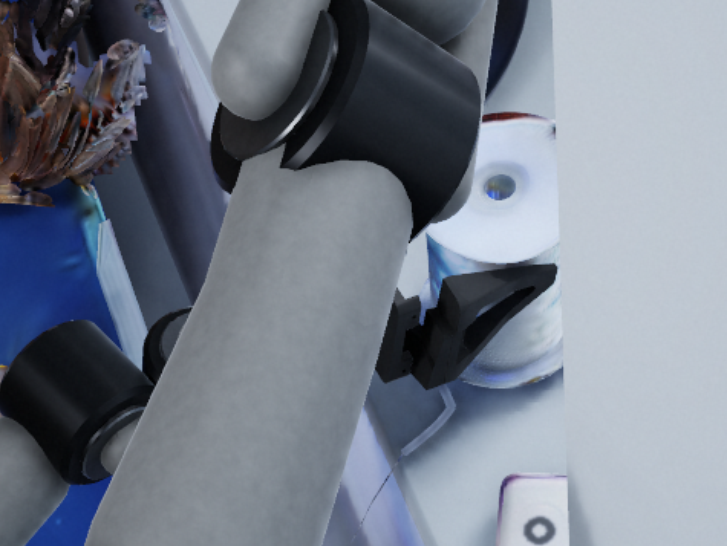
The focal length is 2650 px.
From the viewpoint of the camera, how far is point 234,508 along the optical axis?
89.2 cm

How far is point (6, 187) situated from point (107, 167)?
0.082 metres

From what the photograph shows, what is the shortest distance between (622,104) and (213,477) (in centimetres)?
24.0

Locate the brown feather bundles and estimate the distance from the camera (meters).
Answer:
(14, 106), 1.791 meters

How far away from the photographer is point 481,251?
1.342 metres

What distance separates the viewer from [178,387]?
91.6cm

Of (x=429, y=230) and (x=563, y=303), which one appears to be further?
(x=429, y=230)

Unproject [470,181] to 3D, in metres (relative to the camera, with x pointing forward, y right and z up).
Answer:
(1.001, 0.041, 0.035)

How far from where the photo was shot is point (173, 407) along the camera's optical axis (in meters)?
0.912

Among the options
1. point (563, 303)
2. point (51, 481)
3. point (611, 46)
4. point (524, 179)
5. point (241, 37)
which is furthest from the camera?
point (524, 179)

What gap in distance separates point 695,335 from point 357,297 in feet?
0.714

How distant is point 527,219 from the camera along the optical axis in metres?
1.352

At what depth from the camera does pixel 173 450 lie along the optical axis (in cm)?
90.2

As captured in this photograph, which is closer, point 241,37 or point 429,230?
point 241,37

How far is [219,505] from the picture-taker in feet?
2.924

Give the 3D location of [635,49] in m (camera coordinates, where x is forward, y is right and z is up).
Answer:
(0.689, 0.071, 0.058)

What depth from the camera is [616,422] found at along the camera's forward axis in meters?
0.876

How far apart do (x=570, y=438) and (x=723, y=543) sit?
0.180 metres
